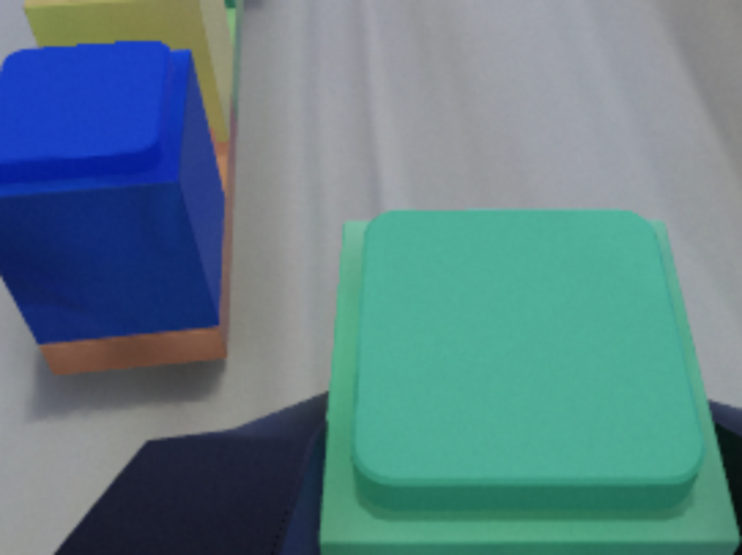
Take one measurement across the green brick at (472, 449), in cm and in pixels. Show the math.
True span: about 3.1 cm
Edges: (325, 449), (719, 449)
Span in the image = 719 - 325 = 394 px
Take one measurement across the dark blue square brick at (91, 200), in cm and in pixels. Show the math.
True span: about 5.1 cm
Edges: (76, 45), (106, 338)
Span in the image = sqrt((106 - 76)^2 + (338 - 45)^2) = 295 px
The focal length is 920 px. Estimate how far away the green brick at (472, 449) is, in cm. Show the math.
Distance from the camera = focal length * true span / span in the image = 920 * 3.1 / 394 = 7.2 cm
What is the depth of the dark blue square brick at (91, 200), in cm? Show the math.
Distance from the camera = focal length * true span / span in the image = 920 * 5.1 / 295 = 15.9 cm
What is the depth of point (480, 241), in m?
0.082
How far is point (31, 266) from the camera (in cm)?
14.6
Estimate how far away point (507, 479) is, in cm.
6.7
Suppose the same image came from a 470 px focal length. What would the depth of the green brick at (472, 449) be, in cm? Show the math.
Distance from the camera = focal length * true span / span in the image = 470 * 3.1 / 394 = 3.7 cm
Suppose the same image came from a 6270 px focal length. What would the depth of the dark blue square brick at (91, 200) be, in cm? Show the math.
Distance from the camera = focal length * true span / span in the image = 6270 * 5.1 / 295 = 108.4 cm
